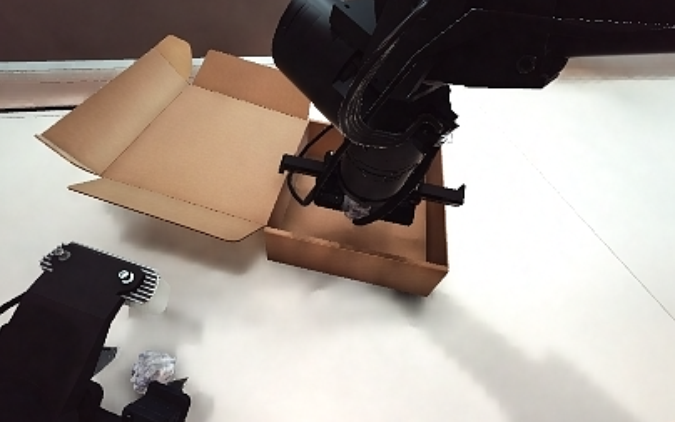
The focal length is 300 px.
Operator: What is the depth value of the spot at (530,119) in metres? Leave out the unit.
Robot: 0.612
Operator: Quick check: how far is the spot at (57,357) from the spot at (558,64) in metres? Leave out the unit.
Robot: 0.251
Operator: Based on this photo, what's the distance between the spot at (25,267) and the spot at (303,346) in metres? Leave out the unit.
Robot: 0.314
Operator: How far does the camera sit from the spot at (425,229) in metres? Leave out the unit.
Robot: 0.400
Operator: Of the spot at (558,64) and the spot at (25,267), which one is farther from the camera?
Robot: spot at (25,267)
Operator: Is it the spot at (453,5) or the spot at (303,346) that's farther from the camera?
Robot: spot at (303,346)
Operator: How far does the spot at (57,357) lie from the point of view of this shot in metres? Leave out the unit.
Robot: 0.136
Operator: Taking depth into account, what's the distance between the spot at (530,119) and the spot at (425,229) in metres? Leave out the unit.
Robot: 0.386
